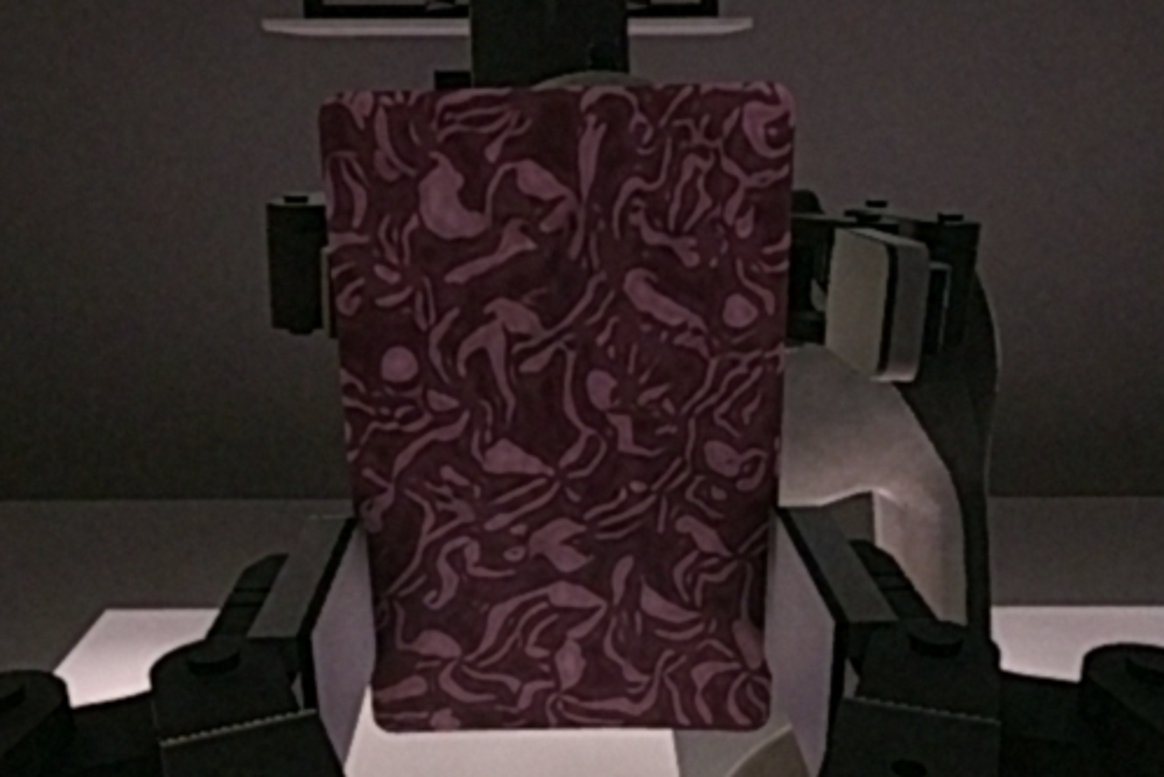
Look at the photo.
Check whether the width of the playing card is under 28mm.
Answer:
No
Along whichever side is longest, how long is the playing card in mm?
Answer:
85mm
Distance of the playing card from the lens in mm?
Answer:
151mm
